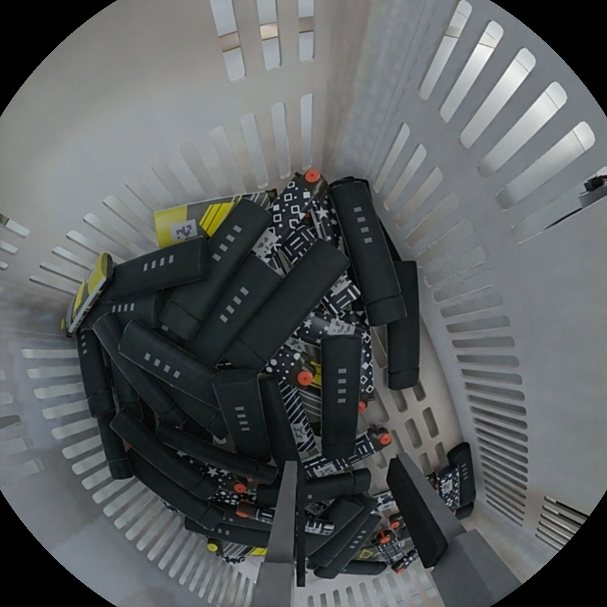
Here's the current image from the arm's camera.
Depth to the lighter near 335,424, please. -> About 0.128 m
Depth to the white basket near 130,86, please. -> About 0.047 m
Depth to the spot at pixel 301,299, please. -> About 0.120 m
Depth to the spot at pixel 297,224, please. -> About 0.132 m
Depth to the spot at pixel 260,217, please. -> About 0.120 m
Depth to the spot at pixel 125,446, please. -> About 0.128 m
